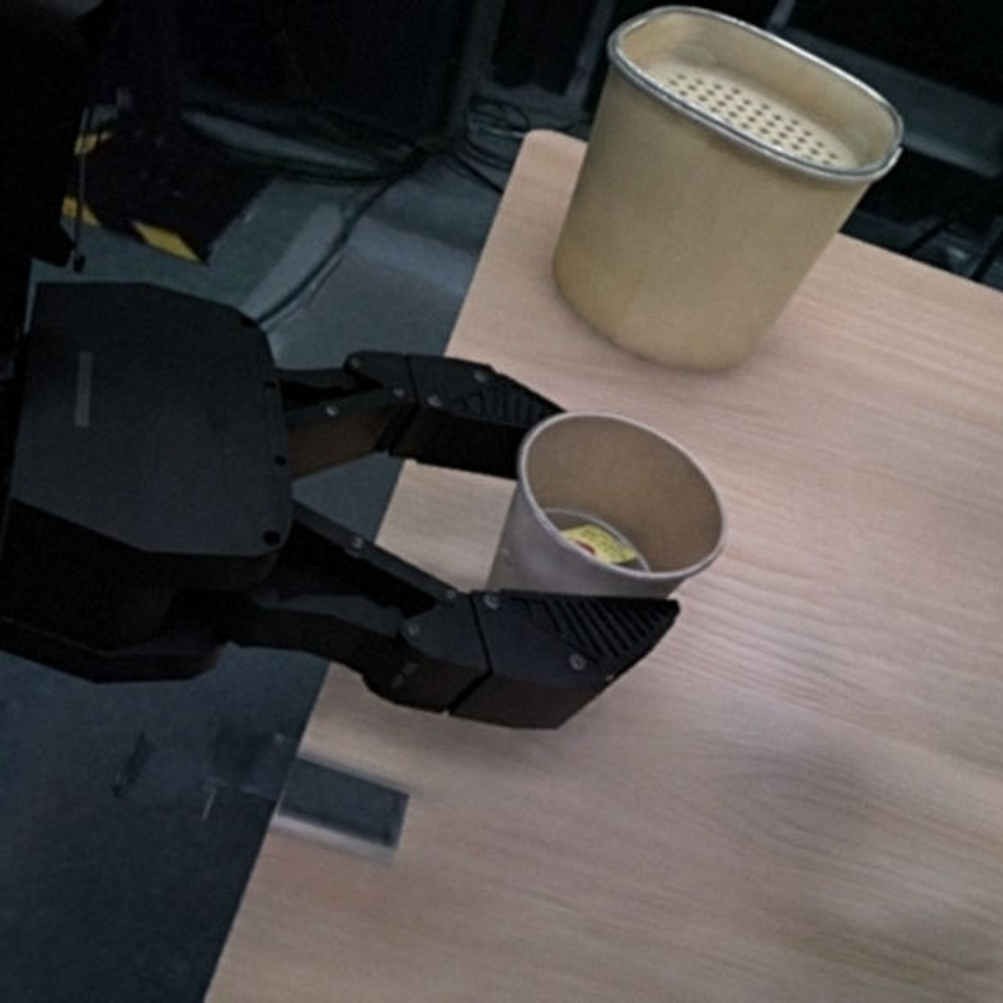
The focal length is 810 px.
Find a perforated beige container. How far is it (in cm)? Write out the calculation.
Pixel: (664, 30)
Edge pixels: (627, 21), (893, 154)
Span in the image = √((893 - 627)² + (154 - 21)²) = 297 px
Actual span ≈ 14.8 cm
Depth = focal length × actual span / span in the image = 810 × 14.8 / 297 = 40.4 cm
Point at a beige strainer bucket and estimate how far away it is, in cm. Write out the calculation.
Pixel: (709, 279)
Edge pixels: (578, 176), (811, 269)
Span in the image = √((811 - 578)² + (269 - 176)²) = 251 px
Actual span ≈ 12.7 cm
Depth = focal length × actual span / span in the image = 810 × 12.7 / 251 = 41.0 cm
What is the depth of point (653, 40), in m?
0.431
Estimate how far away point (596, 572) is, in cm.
23.2
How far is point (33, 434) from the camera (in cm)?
15.6
